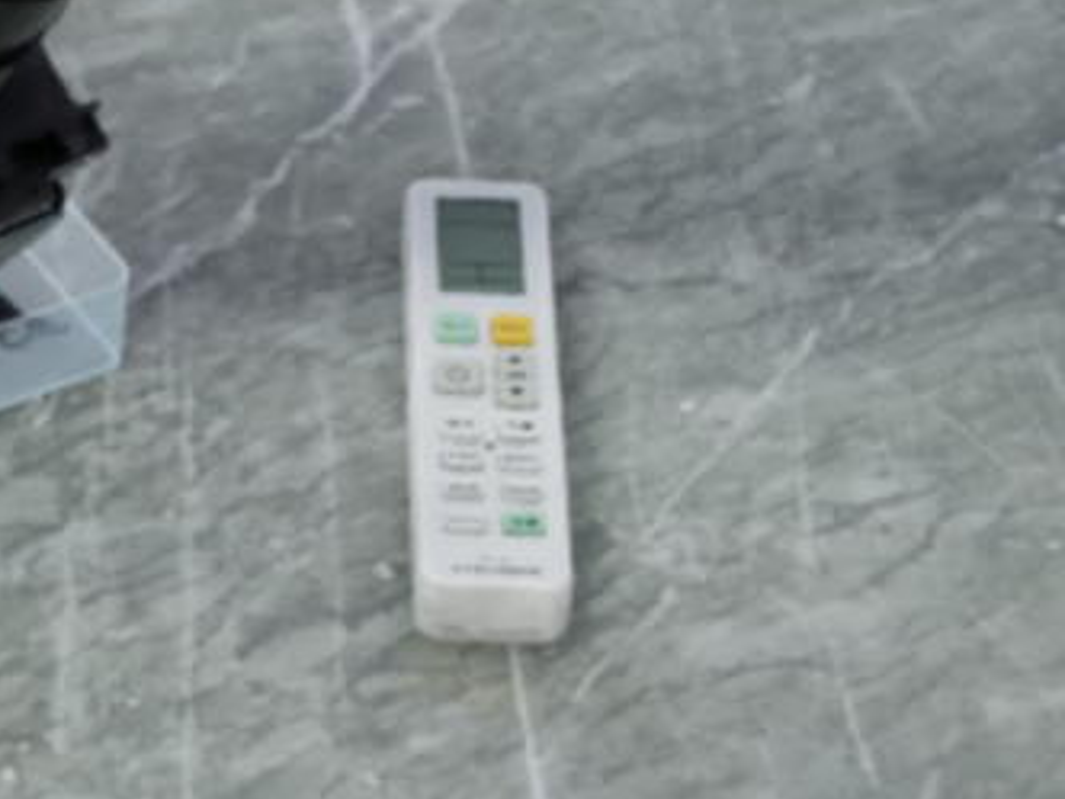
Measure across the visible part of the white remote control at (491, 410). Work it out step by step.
Actual size ~ 3.7 cm
Edge pixels: (407, 413), (561, 408)
Size in pixels = sqrt((561 - 407)**2 + (413 - 408)**2) = 154 px
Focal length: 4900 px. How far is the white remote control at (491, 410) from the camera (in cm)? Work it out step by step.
Distance from the camera = focal length * actual size / size in pixels = 4900 * 3.7 / 154 = 117.7 cm
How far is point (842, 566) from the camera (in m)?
1.17
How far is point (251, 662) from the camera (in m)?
1.13
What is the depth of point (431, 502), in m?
1.15
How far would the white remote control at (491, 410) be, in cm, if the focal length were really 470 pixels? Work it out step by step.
Distance from the camera = focal length * actual size / size in pixels = 470 * 3.7 / 154 = 11.3 cm
